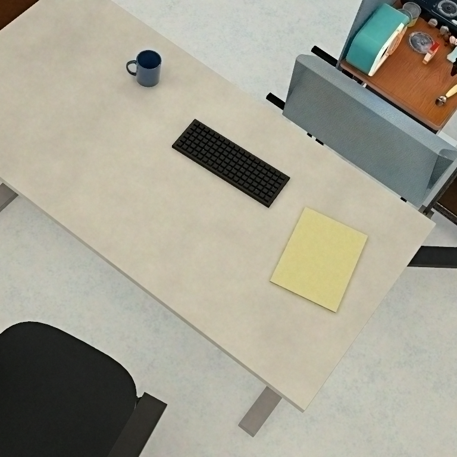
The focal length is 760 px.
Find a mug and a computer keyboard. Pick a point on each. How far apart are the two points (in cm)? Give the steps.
Mug: at (146, 60), depth ≈ 245.5 cm
Computer keyboard: at (241, 173), depth ≈ 234.6 cm
Gap across the image ≈ 48.2 cm
Depth gap = 245.5 − 234.6 = 10.9 cm
Distance = √(gap across the image² + depth gap²) = √(48.2² + 10.9²) = 49.4 cm
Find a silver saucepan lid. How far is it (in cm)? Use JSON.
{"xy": [420, 44], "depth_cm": 274.7}
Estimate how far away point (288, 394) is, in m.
2.061
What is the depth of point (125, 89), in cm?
245.0
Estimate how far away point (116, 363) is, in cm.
228.2
